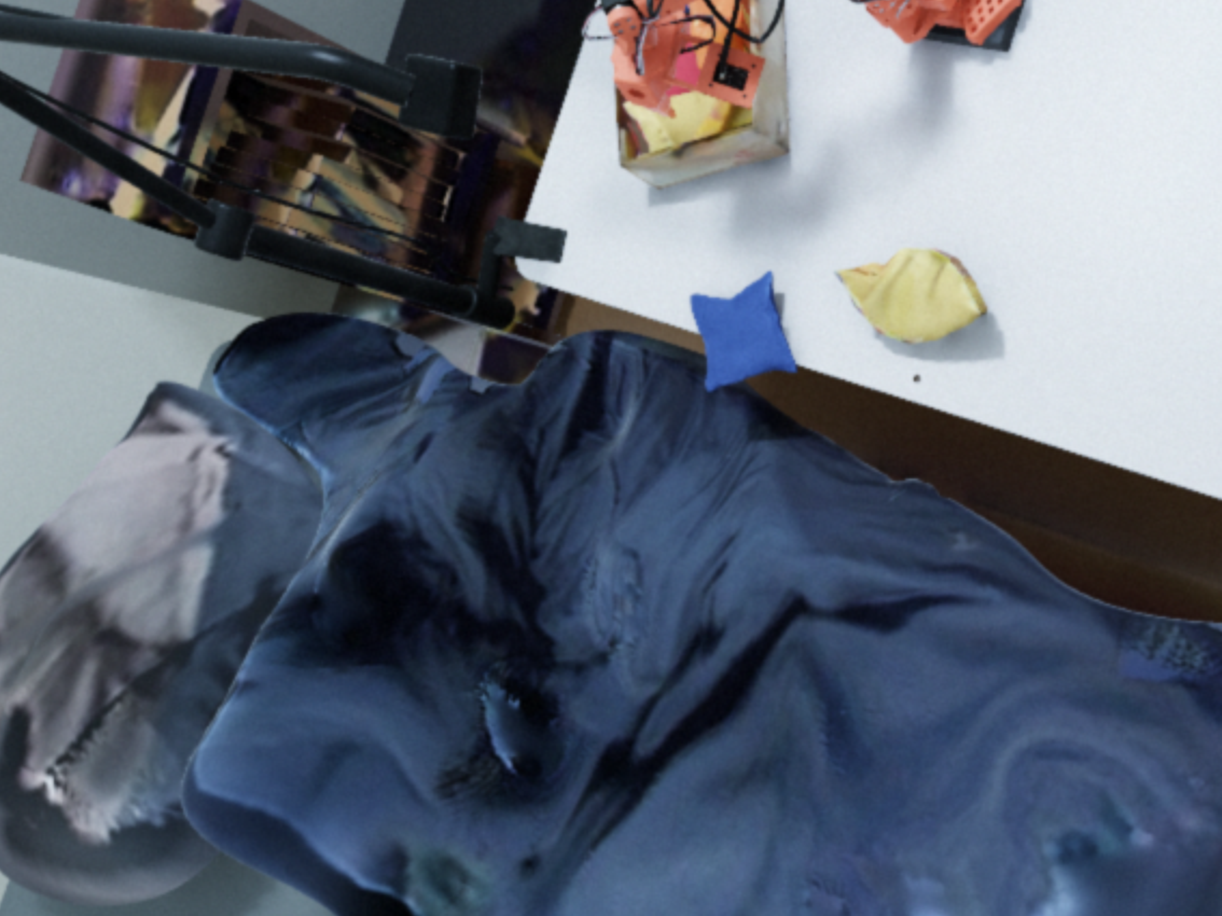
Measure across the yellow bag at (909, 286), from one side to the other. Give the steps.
Actual size ≈ 7.8 cm
Edges: (898, 252), (927, 340)
Apparent size = sqrt((927 - 898)^2 + (340 - 252)^2) = 93 px
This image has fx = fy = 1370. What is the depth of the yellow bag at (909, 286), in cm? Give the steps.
Distance from the camera = focal length * actual size / apparent size = 1370 * 7.8 / 93 = 114.9 cm
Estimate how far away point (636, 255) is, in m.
1.340
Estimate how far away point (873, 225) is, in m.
1.227
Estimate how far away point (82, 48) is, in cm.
80.4
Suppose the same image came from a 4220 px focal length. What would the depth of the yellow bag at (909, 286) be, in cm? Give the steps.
Distance from the camera = focal length * actual size / apparent size = 4220 * 7.8 / 93 = 353.9 cm
